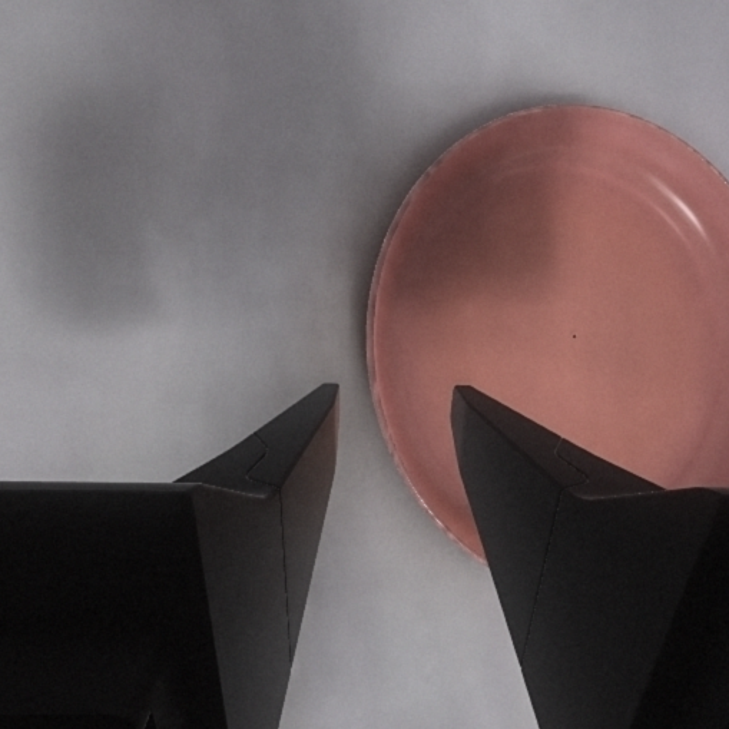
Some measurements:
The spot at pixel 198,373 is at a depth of seventeen centimetres.
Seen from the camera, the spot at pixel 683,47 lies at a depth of twenty-one centimetres.
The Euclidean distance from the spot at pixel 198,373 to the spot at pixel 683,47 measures twenty-nine centimetres.
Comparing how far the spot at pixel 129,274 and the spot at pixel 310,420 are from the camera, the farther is the spot at pixel 129,274.
